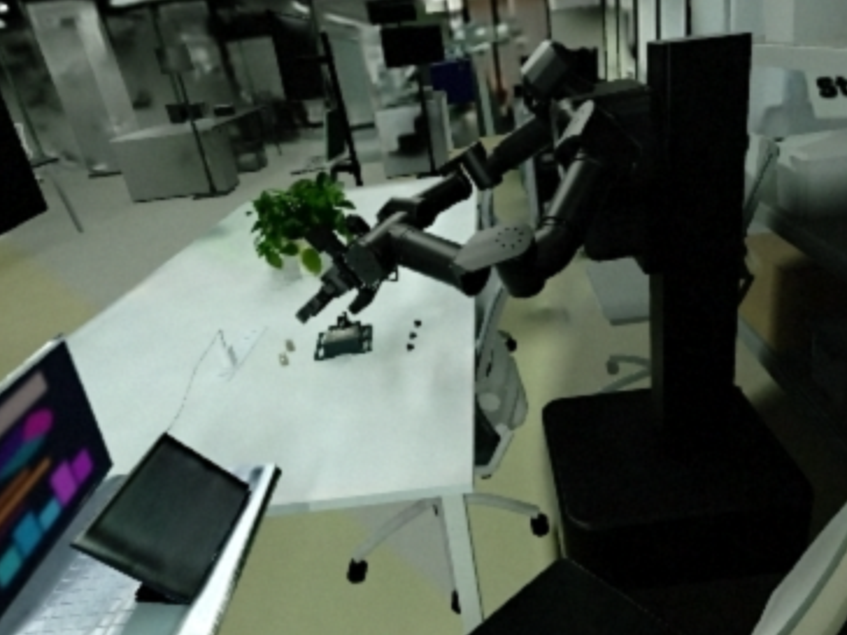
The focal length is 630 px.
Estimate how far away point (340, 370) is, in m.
1.439
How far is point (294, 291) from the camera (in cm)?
194.6
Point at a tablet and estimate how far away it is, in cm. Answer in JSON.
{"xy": [129, 536], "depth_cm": 71.3}
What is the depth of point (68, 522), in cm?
83.5
